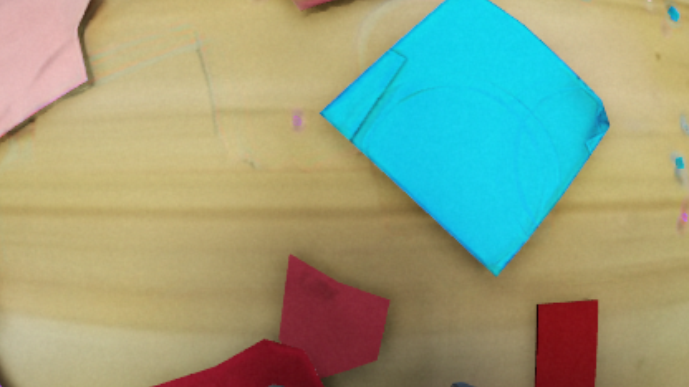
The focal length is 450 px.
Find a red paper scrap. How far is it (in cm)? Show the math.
Pixel: (317, 300)
Edge pixels: (283, 306), (379, 349)
Apparent size = sqrt((379 - 283)^2 + (349 - 306)^2) = 105 px
Real size ≈ 3.8 cm
Distance = focal length * real size / apparent size = 450 * 3.8 / 105 = 16.3 cm
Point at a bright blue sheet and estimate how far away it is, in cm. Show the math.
Pixel: (509, 133)
Edge pixels: (395, 44), (561, 198)
Apparent size = sqrt((561 - 395)^2 + (198 - 44)^2) = 226 px
Real size ≈ 9.1 cm
Distance = focal length * real size / apparent size = 450 * 9.1 / 226 = 18.1 cm
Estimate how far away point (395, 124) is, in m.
0.171
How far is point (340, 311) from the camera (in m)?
0.157
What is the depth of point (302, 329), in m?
0.156
